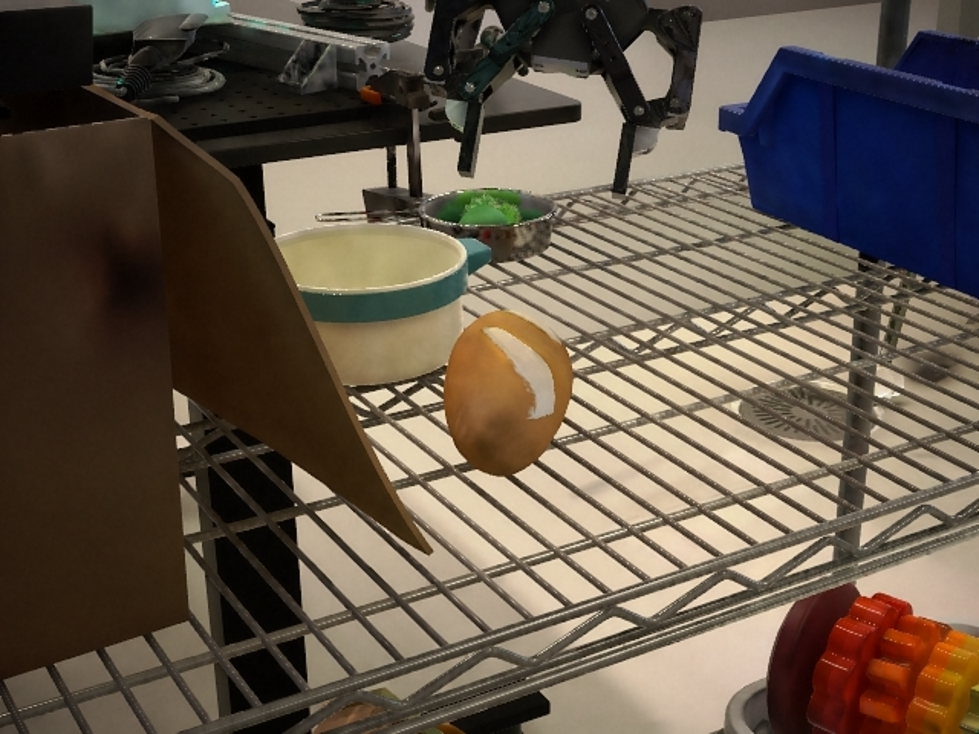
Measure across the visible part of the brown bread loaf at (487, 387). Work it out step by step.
Real span ≈ 6.3 cm
Edge pixels: (445, 373), (565, 413)
Span in pixels = sqrt((565 - 445)^2 + (413 - 373)^2) = 126 px
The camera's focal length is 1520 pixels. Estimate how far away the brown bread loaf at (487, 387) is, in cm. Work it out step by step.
Depth = focal length * real span / span in pixels = 1520 * 6.3 / 126 = 76.0 cm
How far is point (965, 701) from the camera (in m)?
1.235
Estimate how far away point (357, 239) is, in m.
0.938
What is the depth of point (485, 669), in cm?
186.3
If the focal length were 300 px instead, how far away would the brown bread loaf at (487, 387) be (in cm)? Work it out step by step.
Depth = focal length * real span / span in pixels = 300 * 6.3 / 126 = 15.0 cm
